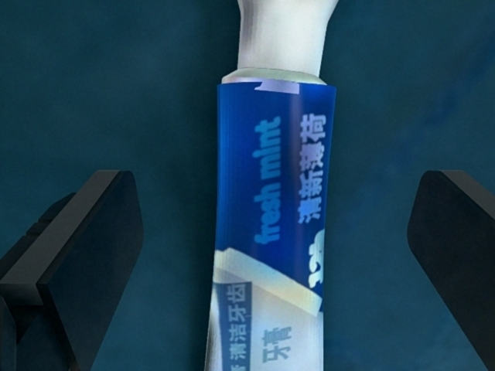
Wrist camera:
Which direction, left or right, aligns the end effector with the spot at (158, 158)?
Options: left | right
left
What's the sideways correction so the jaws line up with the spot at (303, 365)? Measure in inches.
right: 0.5 inches
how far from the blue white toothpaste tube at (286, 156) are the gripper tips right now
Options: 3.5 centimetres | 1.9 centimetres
1.9 centimetres
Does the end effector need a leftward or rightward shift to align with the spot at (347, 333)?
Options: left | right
right
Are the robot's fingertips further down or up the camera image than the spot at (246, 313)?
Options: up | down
up
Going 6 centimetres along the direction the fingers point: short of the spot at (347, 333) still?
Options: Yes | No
No
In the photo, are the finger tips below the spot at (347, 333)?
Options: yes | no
no
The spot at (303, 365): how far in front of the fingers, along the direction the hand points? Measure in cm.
0.6 centimetres
